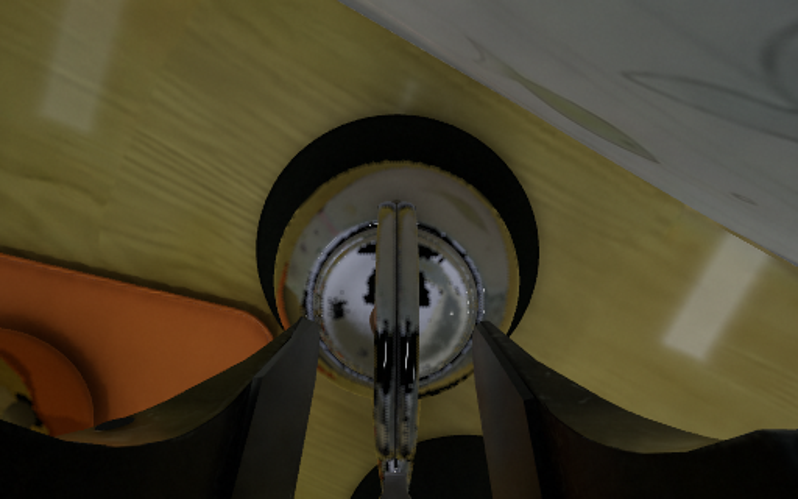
From the fingertips, the distance to the silver teapot @ x=462, y=225 comes to 8 centimeters.
The off-center distance of the spot at pixel x=41, y=230 from the gripper centerline is 23 centimeters left.
The spot at pixel x=293, y=264 lies ahead of the gripper tips, along the gripper axis, by 6 centimeters.
Looking down the gripper's axis, the fingertips are behind the spot at pixel x=496, y=228 by 8 centimeters.
